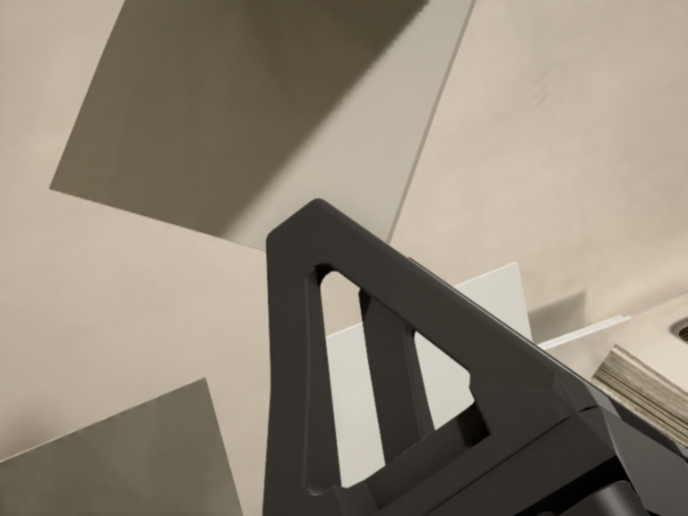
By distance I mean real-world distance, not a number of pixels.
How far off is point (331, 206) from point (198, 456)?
0.181m

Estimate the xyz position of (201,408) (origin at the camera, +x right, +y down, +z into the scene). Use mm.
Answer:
(-45, 48, 440)

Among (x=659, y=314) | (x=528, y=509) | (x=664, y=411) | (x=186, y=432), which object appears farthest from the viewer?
(x=659, y=314)

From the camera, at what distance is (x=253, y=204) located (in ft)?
1.082

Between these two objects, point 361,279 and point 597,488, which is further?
point 361,279

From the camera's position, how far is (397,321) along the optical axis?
0.318m

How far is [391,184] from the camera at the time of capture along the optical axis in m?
0.314

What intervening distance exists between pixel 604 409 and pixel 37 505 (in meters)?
0.227

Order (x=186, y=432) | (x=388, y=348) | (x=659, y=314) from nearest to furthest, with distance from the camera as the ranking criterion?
1. (x=388, y=348)
2. (x=186, y=432)
3. (x=659, y=314)

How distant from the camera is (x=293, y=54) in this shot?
1.103ft

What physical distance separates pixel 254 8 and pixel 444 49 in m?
0.056

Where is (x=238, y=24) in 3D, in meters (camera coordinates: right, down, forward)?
(-0.026, -0.058, 0.347)

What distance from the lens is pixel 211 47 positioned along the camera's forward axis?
0.349 meters

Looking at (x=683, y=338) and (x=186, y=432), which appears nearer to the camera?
(x=186, y=432)

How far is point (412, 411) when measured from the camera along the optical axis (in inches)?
12.24

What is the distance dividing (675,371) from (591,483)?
50.3 centimetres

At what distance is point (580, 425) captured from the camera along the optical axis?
22.5 centimetres

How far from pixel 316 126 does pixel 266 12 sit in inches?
1.44

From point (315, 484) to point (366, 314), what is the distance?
0.074 metres

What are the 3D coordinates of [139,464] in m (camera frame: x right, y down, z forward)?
(-0.063, 0.063, 0.428)

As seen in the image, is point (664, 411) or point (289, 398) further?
point (664, 411)

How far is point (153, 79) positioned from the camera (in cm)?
35.5

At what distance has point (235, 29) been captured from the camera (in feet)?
1.139
